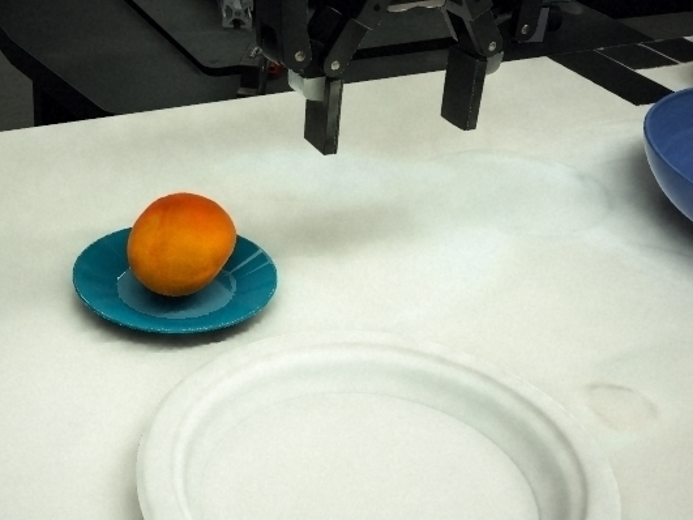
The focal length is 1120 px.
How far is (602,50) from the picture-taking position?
0.919 m

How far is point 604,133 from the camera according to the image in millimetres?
767

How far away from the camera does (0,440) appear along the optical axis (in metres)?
0.437

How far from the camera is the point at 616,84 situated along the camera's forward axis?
85.3 centimetres

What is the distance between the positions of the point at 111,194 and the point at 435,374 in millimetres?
238

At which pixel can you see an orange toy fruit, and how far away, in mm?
[189,244], 506 mm

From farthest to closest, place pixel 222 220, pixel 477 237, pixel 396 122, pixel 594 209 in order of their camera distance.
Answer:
pixel 396 122 > pixel 594 209 > pixel 477 237 > pixel 222 220

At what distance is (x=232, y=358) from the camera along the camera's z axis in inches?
18.34

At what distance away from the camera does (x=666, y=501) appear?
17.60 inches

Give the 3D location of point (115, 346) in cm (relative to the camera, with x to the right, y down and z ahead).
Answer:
(-10.4, 3.9, 49.9)

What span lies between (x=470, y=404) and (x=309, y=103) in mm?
153

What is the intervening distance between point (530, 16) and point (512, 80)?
1.035 ft

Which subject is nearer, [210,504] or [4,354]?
[210,504]

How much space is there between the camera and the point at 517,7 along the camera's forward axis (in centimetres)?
52.4

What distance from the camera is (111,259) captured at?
1.806ft

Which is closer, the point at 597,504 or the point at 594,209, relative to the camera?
the point at 597,504

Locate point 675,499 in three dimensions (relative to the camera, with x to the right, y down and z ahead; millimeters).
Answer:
(130, 94, 448)

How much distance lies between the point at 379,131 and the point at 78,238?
0.775 feet
